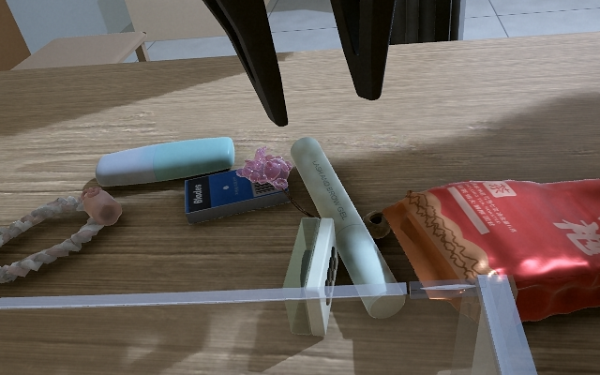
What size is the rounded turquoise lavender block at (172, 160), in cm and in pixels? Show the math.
Physical size ≈ 7.5 cm
Endpoints: (95, 173), (234, 150)
Size in the image = sqrt((234 - 95)^2 + (173 - 150)^2) = 141 px
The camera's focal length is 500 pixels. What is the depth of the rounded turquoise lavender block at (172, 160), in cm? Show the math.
Distance = focal length * physical size / size in the image = 500 * 7.5 / 141 = 26.6 cm
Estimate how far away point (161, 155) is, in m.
0.27
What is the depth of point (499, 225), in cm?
17.4
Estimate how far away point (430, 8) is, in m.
0.56
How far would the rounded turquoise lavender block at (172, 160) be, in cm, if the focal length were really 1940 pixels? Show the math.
Distance = focal length * physical size / size in the image = 1940 * 7.5 / 141 = 103.2 cm
